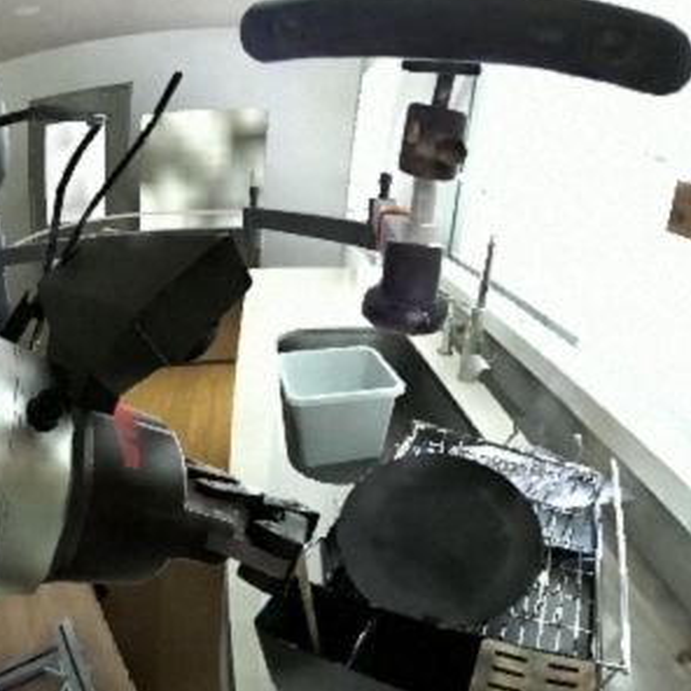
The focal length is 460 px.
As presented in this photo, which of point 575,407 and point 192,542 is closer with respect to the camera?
point 192,542

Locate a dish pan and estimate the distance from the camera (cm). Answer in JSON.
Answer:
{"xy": [332, 423], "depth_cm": 108.9}

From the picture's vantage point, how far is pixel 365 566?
43.5 cm

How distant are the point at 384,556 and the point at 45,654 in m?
0.600

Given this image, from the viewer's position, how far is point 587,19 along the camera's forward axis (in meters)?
0.110

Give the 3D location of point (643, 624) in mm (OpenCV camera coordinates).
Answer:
(401, 375, 455)

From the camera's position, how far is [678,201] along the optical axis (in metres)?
0.241

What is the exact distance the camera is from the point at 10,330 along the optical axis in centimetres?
17.9

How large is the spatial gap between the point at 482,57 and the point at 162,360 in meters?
0.142

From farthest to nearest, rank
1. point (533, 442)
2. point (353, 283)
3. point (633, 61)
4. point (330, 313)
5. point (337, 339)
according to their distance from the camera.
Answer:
point (353, 283)
point (330, 313)
point (337, 339)
point (533, 442)
point (633, 61)

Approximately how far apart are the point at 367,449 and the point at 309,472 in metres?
0.161

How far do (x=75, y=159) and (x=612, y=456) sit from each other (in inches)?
32.21

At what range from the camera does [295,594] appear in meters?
0.364

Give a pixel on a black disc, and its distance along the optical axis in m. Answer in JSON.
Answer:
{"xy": [400, 517], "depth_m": 0.492}

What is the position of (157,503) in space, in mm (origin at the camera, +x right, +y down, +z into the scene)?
(-71, 54, 156)

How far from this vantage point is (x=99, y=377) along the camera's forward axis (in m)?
0.137

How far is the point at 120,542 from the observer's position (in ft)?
0.465

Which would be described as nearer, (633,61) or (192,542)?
(633,61)

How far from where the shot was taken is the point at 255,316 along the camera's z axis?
1.523 meters
